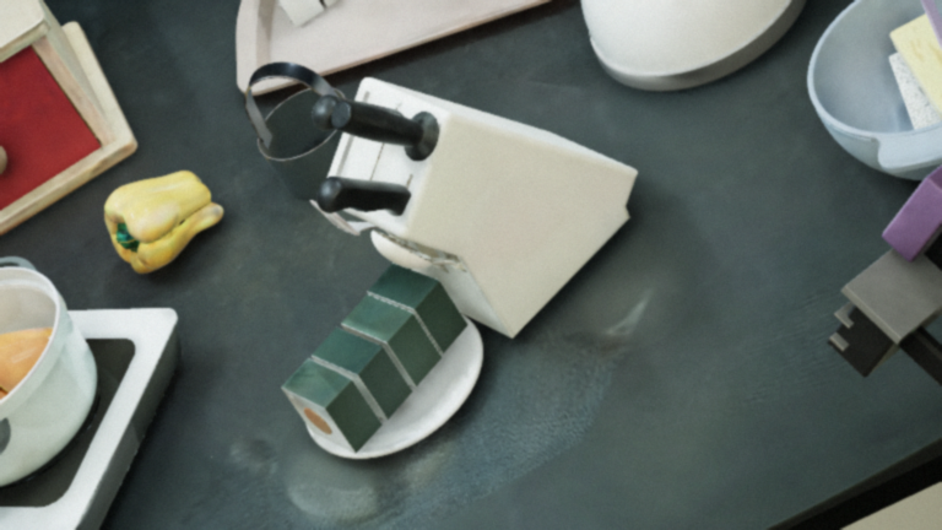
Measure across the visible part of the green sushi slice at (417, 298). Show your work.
True size ≈ 4.9 cm
Edges: (385, 272), (459, 333)
Size in the image = √((459 - 385)² + (333 - 272)²) = 96 px
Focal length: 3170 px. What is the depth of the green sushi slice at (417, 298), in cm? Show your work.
Distance = focal length · true size / size in the image = 3170 · 4.9 / 96 = 161.8 cm
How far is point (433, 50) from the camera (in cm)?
180.7
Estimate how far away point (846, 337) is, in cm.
117.8
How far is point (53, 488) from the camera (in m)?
1.630
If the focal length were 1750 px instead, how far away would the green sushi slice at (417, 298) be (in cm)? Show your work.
Distance = focal length · true size / size in the image = 1750 · 4.9 / 96 = 89.3 cm
